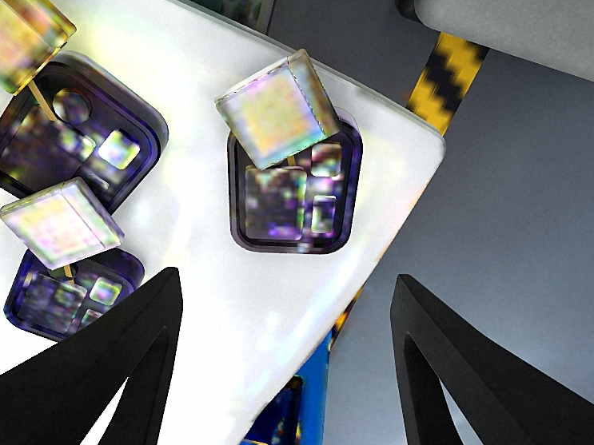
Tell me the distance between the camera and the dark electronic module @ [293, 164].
13.8 centimeters.
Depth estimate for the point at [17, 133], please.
13.0 centimeters.
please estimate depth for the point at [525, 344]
132.8 centimeters.
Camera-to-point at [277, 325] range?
19.3 centimeters.
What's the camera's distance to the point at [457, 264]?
115.0 centimeters.
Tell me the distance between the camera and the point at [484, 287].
119.6 centimeters.
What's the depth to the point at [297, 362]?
20.7 centimeters.
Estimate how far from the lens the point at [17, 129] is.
12.9 centimeters.
